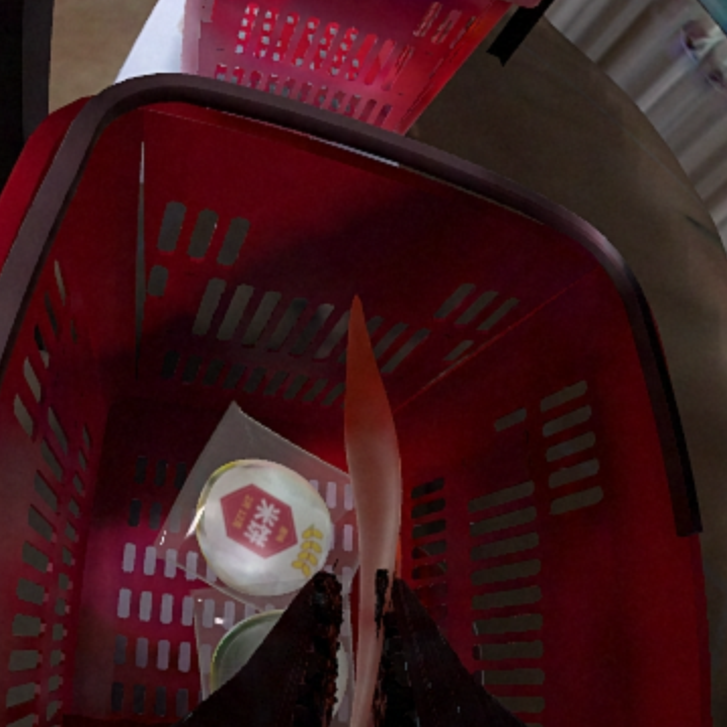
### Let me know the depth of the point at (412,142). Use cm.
Maybe 19.7 cm.

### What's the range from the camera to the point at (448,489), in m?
It's about 0.310 m away.

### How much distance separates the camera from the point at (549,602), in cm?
Depth: 23.1 cm.

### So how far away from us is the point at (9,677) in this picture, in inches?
Approximately 5.5 in.

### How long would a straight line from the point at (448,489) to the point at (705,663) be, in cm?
Around 16.9 cm, point to point.

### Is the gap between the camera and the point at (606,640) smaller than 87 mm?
No

